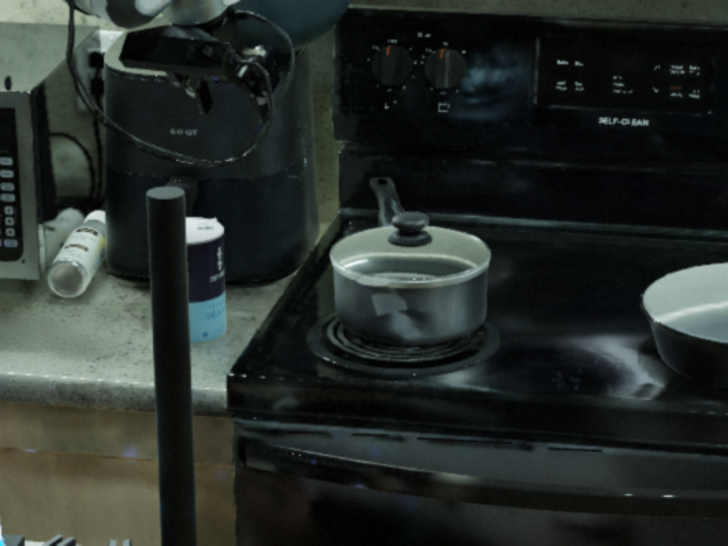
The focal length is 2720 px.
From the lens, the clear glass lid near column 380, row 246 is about 3.22 metres away.
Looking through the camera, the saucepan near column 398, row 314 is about 3.18 metres away.
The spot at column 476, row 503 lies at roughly 3.04 metres from the camera.
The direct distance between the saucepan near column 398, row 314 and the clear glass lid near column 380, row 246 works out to 0.09 metres.
